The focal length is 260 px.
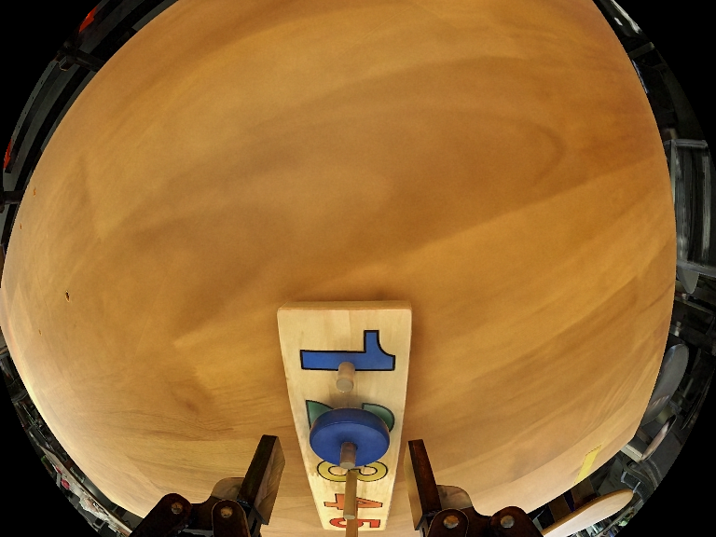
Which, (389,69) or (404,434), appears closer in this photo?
(389,69)

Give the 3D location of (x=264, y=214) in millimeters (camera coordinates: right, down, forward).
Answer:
(-39, -23, 101)

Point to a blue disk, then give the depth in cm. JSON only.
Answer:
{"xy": [375, 446], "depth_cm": 9.8}

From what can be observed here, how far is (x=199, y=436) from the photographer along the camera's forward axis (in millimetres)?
130

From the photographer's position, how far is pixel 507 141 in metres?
0.093

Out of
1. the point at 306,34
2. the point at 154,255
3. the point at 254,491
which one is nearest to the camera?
the point at 254,491

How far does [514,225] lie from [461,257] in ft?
0.102

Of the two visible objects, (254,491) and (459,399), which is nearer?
(254,491)

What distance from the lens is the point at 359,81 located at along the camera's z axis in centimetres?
8.9

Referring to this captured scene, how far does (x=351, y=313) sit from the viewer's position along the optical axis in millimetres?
96

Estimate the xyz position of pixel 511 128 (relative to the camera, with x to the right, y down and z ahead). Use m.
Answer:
(0.071, -0.065, 0.091)

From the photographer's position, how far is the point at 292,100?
3.59 inches

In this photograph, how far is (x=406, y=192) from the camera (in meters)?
0.099

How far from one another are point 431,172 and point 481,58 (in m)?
0.071

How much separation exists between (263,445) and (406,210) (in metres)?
0.115

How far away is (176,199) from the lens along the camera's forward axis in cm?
10.0

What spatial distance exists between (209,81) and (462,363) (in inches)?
7.48

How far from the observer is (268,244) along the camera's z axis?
4.08 inches
